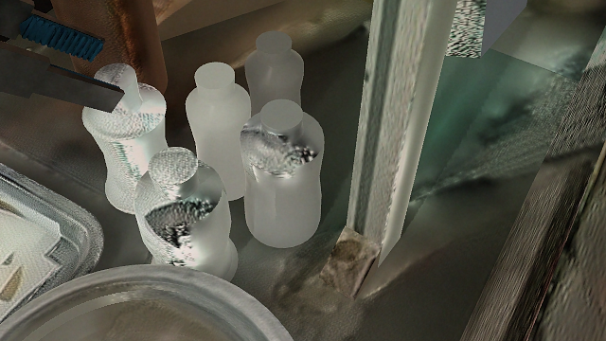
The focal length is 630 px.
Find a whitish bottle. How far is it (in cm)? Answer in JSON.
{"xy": [169, 225], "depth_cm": 36.2}
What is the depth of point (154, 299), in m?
0.39
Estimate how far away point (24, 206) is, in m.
0.46
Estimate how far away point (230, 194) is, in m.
0.47
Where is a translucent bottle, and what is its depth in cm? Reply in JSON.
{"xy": [280, 178], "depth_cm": 38.9}
